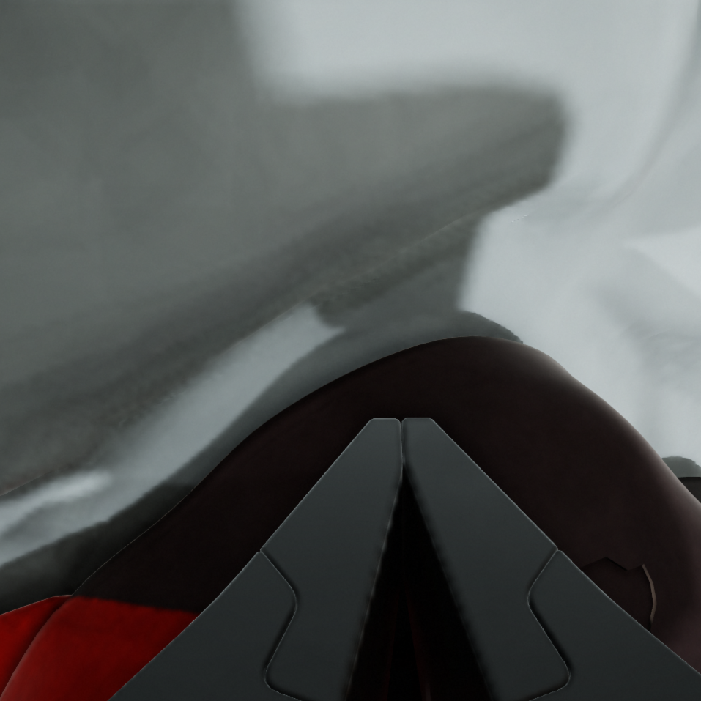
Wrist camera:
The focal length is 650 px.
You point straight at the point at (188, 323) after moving 30 millimetres to the left and 16 millimetres up.
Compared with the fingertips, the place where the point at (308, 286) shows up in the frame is higher.
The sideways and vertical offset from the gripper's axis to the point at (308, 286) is 13 millimetres to the left and 19 millimetres up.
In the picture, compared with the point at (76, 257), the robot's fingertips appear lower.
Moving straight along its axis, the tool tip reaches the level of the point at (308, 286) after 16 millimetres.
